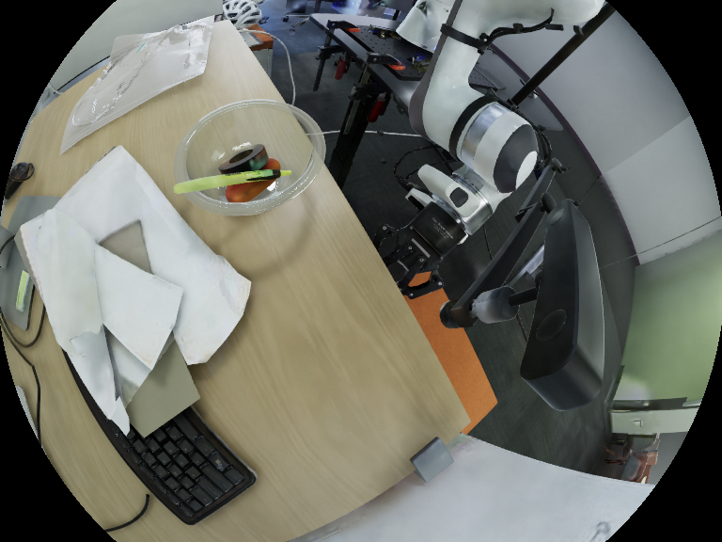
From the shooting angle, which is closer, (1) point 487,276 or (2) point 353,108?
(1) point 487,276

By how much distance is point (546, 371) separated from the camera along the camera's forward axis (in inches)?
2.76

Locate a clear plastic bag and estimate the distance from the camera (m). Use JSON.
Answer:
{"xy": [174, 56], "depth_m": 0.301}

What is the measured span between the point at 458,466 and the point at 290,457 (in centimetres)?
23.5

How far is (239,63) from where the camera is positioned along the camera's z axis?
365 mm

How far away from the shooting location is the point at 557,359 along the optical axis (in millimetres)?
69

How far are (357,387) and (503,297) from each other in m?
0.198

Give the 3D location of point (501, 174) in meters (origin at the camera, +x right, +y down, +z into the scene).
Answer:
(0.158, -0.108, 0.238)

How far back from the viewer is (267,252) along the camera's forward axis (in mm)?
290

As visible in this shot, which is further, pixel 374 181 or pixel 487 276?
pixel 374 181

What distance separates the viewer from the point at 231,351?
0.813 feet

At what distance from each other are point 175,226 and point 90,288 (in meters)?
0.128

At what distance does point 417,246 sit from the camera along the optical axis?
0.368 metres

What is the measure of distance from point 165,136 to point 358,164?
1064 mm

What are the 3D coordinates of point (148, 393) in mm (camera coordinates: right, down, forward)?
(-224, 129, 174)

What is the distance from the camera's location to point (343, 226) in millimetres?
327

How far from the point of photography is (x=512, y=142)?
0.206 meters

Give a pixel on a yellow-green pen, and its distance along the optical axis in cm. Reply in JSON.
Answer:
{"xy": [225, 182], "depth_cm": 22.7}

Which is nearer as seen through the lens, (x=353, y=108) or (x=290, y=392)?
(x=290, y=392)
